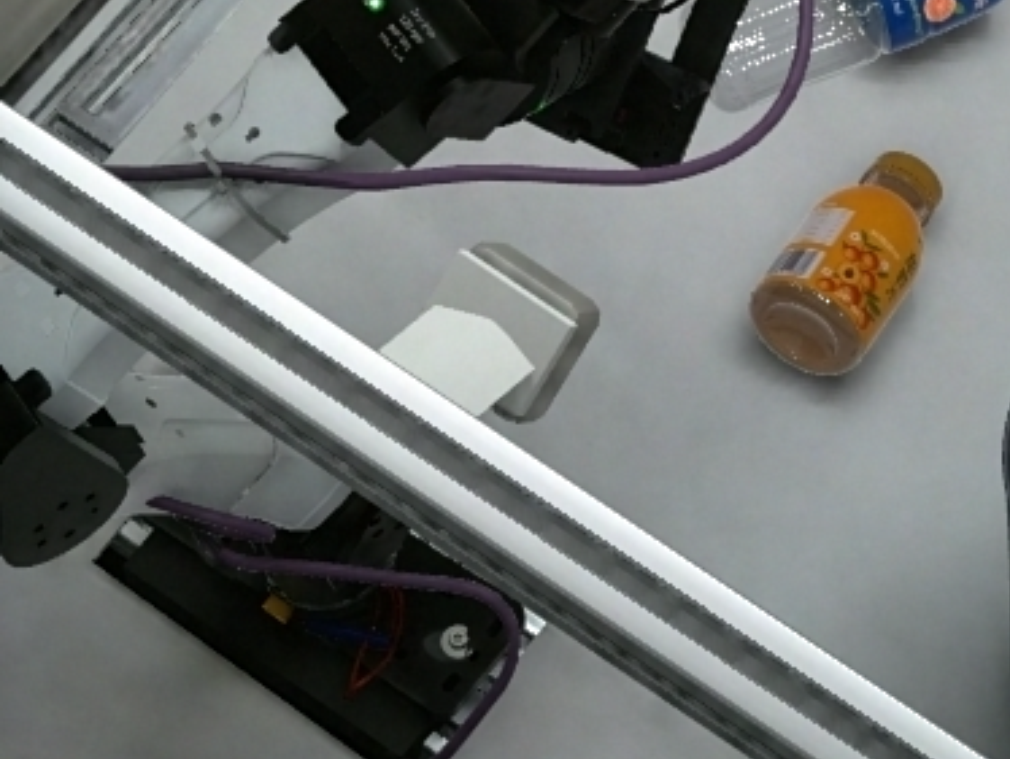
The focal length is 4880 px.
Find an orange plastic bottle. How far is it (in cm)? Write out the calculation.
Location: (825, 328)
Edges: (783, 358), (910, 175)
Size in the image = √((910 - 783)² + (358 - 175)²) = 223 px
True size ≈ 11.6 cm
Depth = focal length × true size / size in the image = 4880 × 11.6 / 223 = 253.8 cm
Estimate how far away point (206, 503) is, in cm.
221.7
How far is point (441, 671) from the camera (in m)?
2.388
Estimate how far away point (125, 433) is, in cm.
211.1
